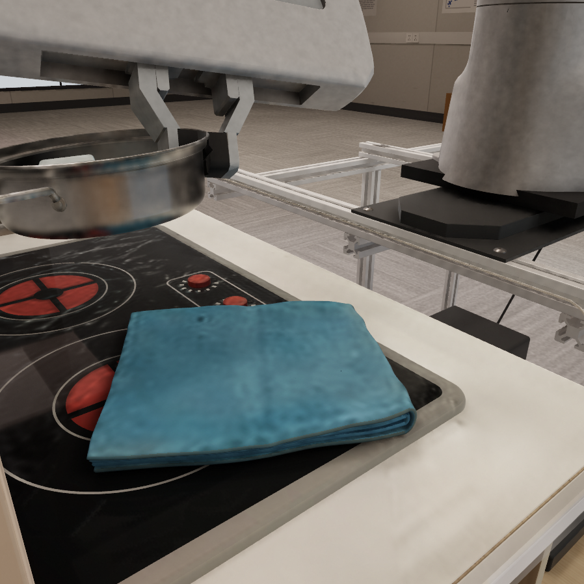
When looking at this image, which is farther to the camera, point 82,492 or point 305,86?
point 305,86

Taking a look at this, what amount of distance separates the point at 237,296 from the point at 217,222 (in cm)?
15.5

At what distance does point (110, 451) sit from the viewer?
0.564ft

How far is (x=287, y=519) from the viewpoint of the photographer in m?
0.163

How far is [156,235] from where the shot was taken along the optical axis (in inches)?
15.16

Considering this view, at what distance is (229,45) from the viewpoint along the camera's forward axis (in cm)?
25.6

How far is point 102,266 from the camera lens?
33.2cm

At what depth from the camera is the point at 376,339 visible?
0.862 feet

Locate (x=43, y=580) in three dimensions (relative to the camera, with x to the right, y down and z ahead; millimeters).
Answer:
(-64, 74, 141)

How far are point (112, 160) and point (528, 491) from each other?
0.182 m

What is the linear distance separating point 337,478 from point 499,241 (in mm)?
282

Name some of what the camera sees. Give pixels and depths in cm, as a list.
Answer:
- blue folded cloth (168, 409): 19.2 cm
- silver metal pot (102, 190): 20.6 cm

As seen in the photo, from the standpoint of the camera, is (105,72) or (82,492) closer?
(82,492)

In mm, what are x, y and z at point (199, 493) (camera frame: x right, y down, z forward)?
(-28, 62, 168)

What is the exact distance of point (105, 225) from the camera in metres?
0.212

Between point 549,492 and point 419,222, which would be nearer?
point 549,492

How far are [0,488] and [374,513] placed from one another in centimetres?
11.8

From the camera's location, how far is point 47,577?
0.142 meters
